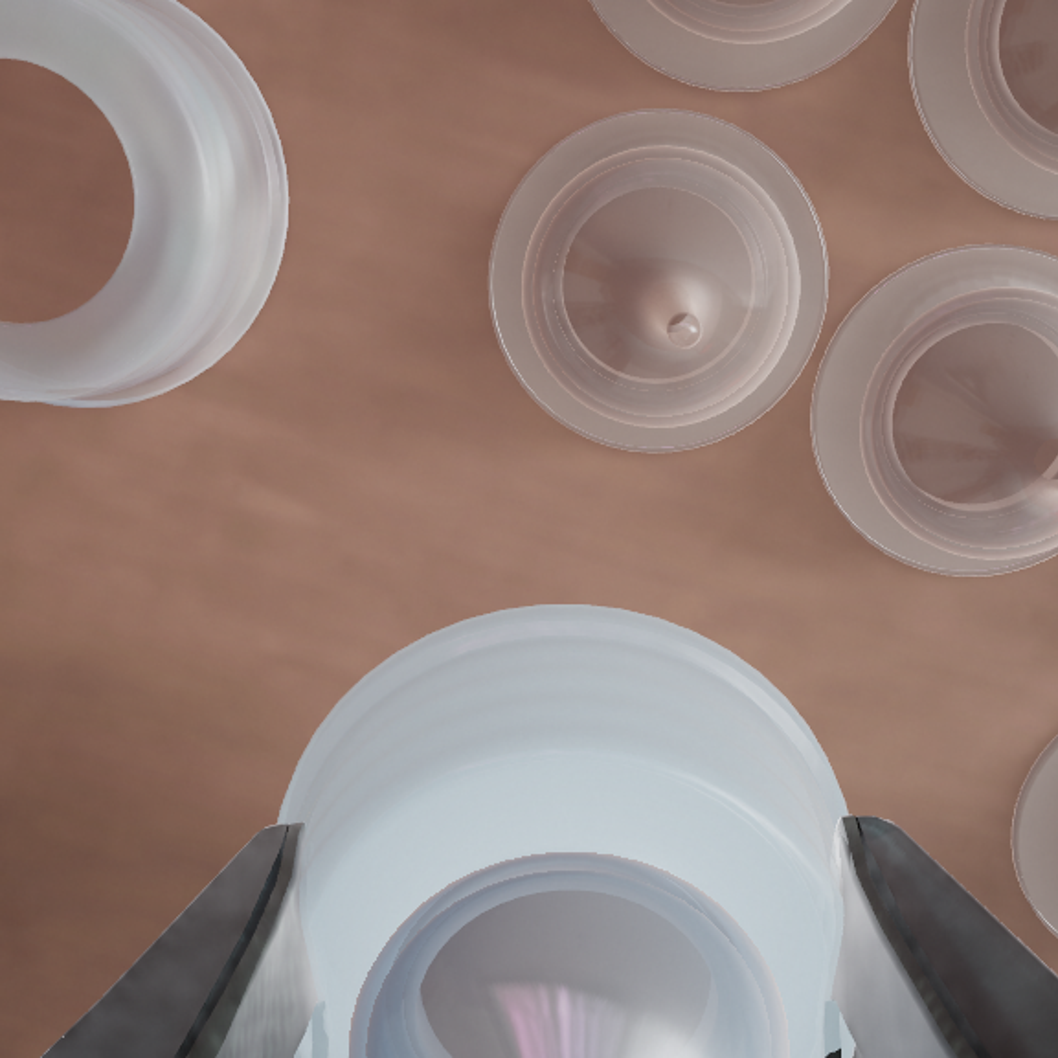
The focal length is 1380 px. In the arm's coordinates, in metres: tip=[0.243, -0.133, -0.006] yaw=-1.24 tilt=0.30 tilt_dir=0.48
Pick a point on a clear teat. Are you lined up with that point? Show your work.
Clear teat: at (616, 248)
Going straight down, the gripper lands at: (578, 642)
Offset right in the picture ≈ 0.005 m
Offset up in the picture ≈ 0.044 m
Picture right, in the arm's axes = (cos(yaw), sin(yaw)) = (cos(-1.24), sin(-1.24)) = (0.325, -0.946)
Picture up, in the arm's axes = (-sin(yaw), cos(yaw)) = (0.946, 0.325)
Move = offset right × picture right + offset up × picture up = 0.005 × (0.325, -0.946) + 0.044 × (0.946, 0.325) = (0.043, 0.010) m
New position = tip + move = (0.243, -0.133) + (0.043, 0.010) = (0.286, -0.123) m
Distance to move = √(0.043² + 0.010²) = 0.044 m
Lined up (within 0.02 m)? 0.044 ≥ 0.02, so no
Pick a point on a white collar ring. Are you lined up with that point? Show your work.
White collar ring: at (208, 157)
Going straight down, the gripper lands at: (578, 642)
Offset right in the picture ≈ -0.033 m
Offset up in the picture ≈ 0.052 m
Picture right, in the arm's axes = (cos(yaw), sin(yaw)) = (cos(-1.24), sin(-1.24)) = (0.325, -0.946)
Picture up, in the arm's axes = (-sin(yaw), cos(yaw)) = (0.946, 0.325)
Move = offset right × picture right + offset up × picture up = -0.033 × (0.325, -0.946) + 0.052 × (0.946, 0.325) = (0.038, 0.048) m
New position = tip + move = (0.243, -0.133) + (0.038, 0.048) = (0.281, -0.085) m
Distance to move = √(0.038² + 0.048²) = 0.061 m
Lined up (within 0.02 m)? 0.061 ≥ 0.02, so no
